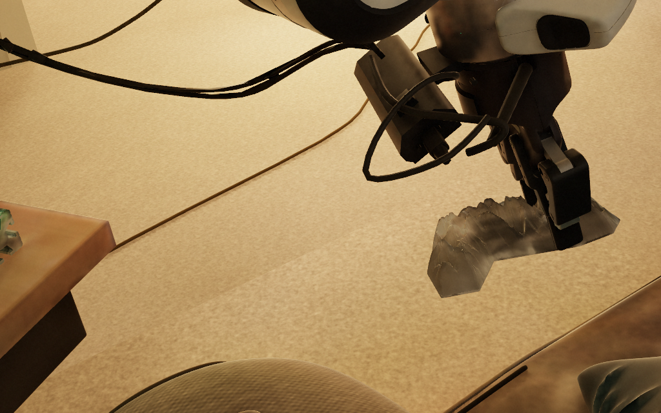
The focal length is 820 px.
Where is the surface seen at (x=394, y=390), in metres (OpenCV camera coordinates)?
(0.119, 0.339, 1.520)

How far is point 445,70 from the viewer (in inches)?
21.44

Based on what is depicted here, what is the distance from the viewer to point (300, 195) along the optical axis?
2.14 m

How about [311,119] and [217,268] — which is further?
[311,119]

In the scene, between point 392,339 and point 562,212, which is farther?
point 392,339

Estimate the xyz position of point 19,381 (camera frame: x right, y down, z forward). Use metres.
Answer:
(-0.246, 0.139, 0.651)

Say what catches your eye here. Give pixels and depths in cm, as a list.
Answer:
- clear plastic wrapper (471,261): 61.1 cm

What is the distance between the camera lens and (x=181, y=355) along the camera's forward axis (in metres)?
1.66

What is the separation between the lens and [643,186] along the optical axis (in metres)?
2.01

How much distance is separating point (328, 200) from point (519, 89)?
159.7 centimetres

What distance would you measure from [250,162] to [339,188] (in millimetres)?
312

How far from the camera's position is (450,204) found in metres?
2.03

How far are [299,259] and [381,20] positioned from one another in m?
1.47

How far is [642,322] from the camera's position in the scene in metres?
0.88

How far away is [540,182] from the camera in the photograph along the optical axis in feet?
1.95

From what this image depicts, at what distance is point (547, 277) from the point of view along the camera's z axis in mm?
1749

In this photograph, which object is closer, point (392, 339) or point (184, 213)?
point (392, 339)

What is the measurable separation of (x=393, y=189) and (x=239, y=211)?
0.40m
